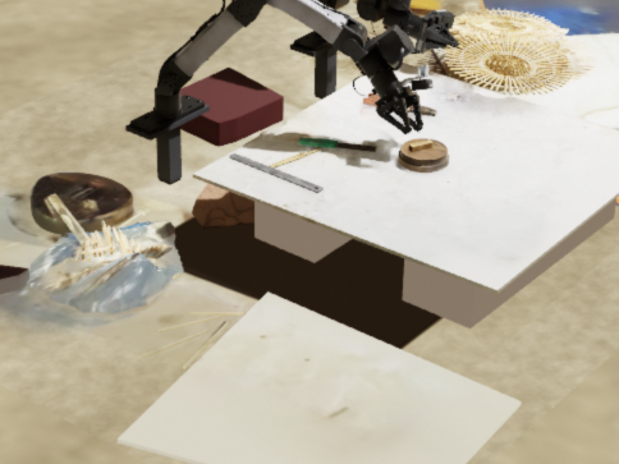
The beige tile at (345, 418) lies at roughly 320 cm from the camera.
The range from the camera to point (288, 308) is 353 cm.
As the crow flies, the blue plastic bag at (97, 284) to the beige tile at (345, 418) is 68 cm.
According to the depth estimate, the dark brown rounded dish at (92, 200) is 386 cm from the camera.
